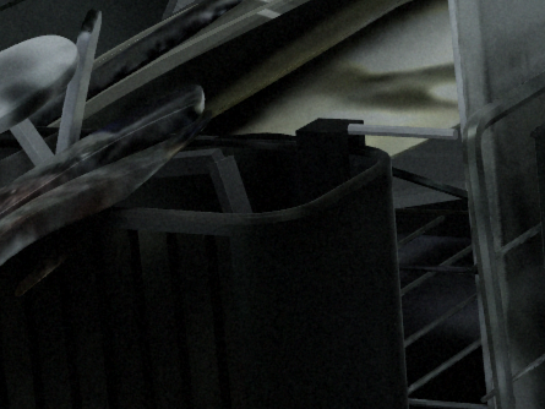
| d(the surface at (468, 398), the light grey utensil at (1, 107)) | 14.2 in. |
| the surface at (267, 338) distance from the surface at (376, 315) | 1.4 in. |
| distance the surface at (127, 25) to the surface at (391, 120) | 12.6 in. |
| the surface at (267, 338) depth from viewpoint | 39.9 in. |
